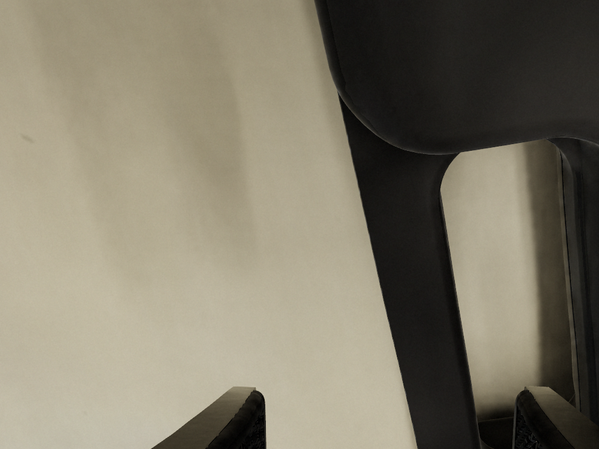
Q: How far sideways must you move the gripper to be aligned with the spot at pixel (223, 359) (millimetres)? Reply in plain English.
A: Close to 45 mm to the left.
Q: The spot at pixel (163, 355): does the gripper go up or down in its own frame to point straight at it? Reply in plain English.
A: The gripper should go down.
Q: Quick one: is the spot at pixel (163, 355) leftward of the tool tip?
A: yep
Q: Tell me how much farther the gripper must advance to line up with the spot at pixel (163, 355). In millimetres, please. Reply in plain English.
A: I'd say 67 mm.
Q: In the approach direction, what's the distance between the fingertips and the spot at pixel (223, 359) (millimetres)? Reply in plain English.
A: 68 mm forward.
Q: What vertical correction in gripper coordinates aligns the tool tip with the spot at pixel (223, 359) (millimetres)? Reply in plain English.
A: It's 17 mm down.
